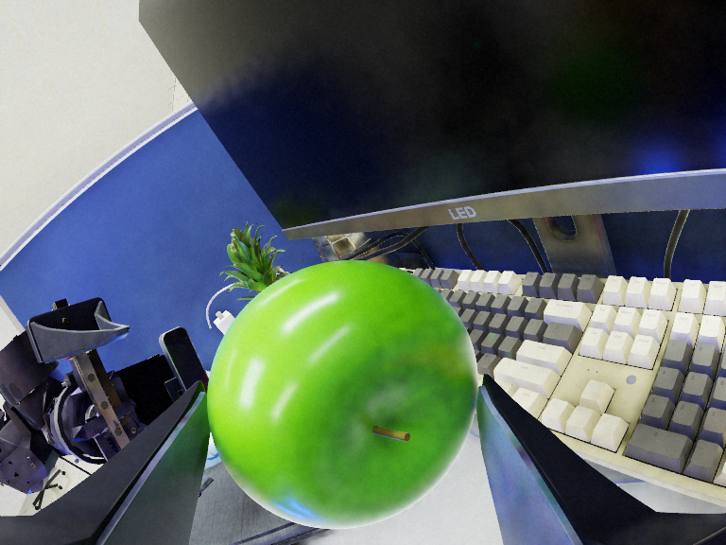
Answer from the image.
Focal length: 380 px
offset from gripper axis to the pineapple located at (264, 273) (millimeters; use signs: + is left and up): [121, -166]
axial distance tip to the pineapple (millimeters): 355
